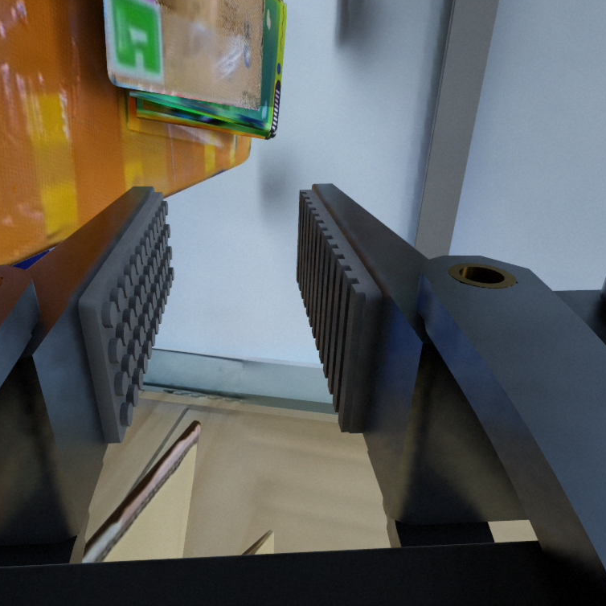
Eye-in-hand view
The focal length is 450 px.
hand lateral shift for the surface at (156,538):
Left: 41 millimeters.
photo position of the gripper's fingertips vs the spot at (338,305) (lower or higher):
Higher.
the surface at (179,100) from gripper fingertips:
171 millimeters.
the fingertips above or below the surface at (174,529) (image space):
Above.
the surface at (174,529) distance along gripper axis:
63 millimeters.
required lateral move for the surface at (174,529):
Left.
